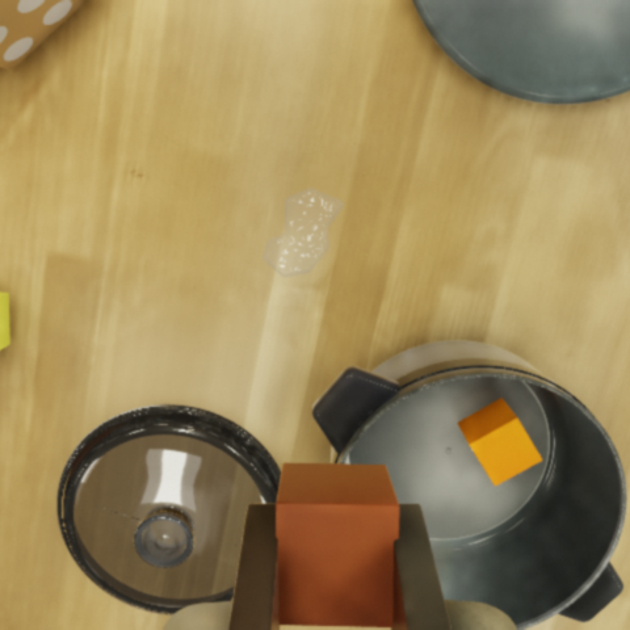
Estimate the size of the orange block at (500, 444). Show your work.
Physical size ≈ 3.5 cm
Edges: (480, 409), (518, 473)
Apparent size = √((518 - 480)² + (473 - 409)²) = 74 px
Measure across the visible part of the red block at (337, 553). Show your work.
Physical size ≈ 3.4 cm
Edges: (337, 463), (337, 626)
Apparent size = 626 - 463 = 163 px
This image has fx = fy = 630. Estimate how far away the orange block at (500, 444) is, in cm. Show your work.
Distance from the camera = focal length × physical size / apparent size = 630 × 3.5 / 74 = 29.8 cm
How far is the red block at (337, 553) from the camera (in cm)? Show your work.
Distance from the camera = focal length × physical size / apparent size = 630 × 3.4 / 163 = 13.1 cm
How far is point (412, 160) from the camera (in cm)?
28.8
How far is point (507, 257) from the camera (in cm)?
29.9
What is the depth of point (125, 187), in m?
0.292
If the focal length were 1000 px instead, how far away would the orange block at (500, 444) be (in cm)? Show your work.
Distance from the camera = focal length × physical size / apparent size = 1000 × 3.5 / 74 = 47.3 cm
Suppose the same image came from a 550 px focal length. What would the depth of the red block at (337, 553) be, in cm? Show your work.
Distance from the camera = focal length × physical size / apparent size = 550 × 3.4 / 163 = 11.5 cm
